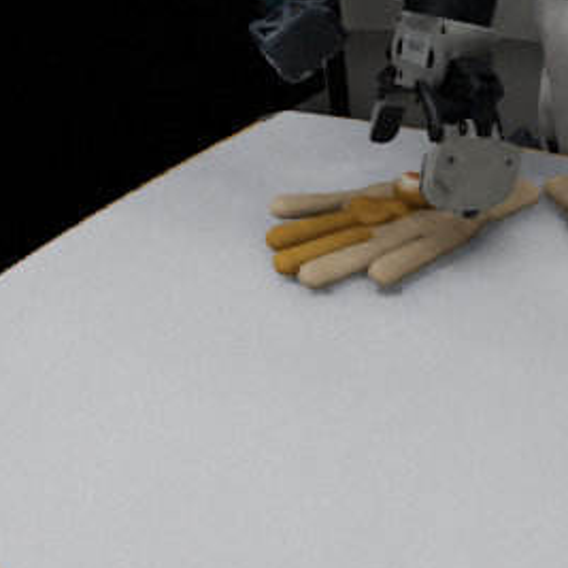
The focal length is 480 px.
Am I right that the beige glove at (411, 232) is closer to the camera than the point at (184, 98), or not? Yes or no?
Yes
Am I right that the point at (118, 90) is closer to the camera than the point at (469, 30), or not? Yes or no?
No
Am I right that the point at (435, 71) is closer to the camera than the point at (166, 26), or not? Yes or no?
Yes
